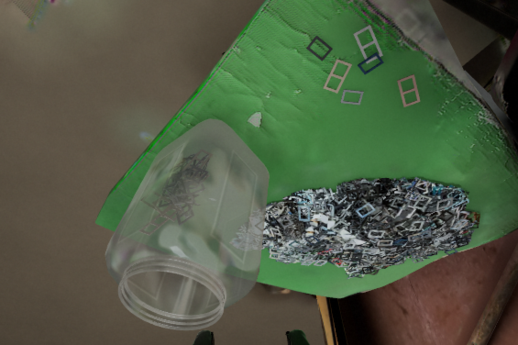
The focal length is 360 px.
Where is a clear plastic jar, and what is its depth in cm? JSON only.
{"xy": [204, 248], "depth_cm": 25.9}
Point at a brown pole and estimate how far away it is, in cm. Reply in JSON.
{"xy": [500, 299], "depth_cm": 58.2}
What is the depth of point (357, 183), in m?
0.41
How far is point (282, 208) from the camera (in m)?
0.44
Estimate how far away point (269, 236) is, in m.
0.49
